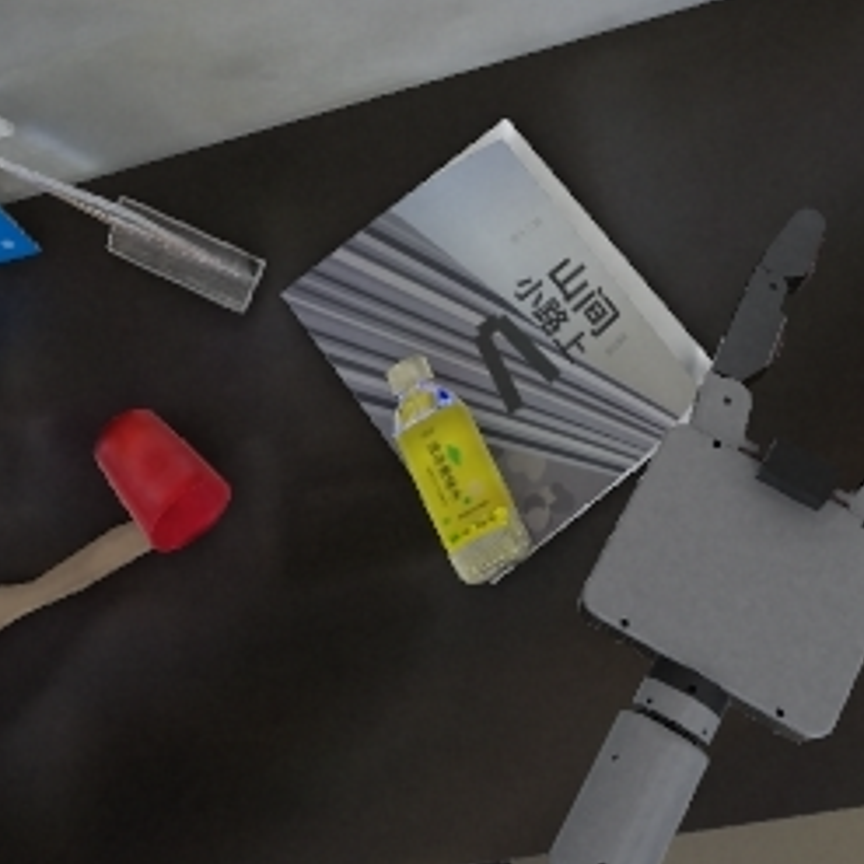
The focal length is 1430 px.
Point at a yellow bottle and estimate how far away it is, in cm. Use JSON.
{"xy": [480, 529], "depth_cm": 103.7}
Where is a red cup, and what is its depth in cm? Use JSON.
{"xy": [169, 512], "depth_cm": 116.8}
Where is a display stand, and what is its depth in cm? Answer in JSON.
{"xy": [166, 257], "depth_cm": 123.7}
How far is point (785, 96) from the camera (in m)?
1.117
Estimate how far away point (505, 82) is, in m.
1.191
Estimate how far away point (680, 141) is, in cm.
113.3
